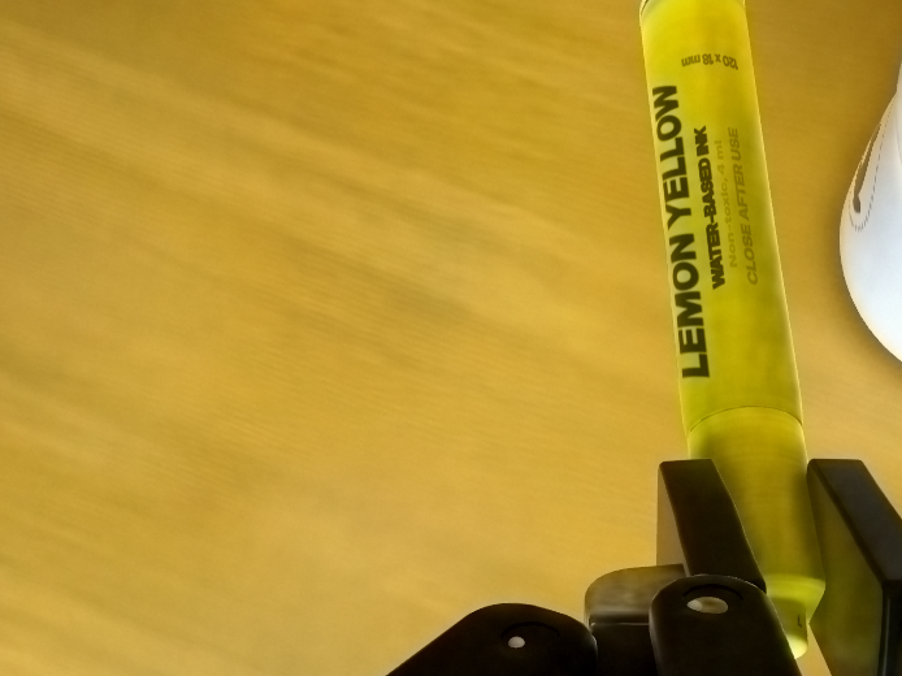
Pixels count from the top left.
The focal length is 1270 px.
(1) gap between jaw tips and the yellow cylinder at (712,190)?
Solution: Approximately 2.1 inches.
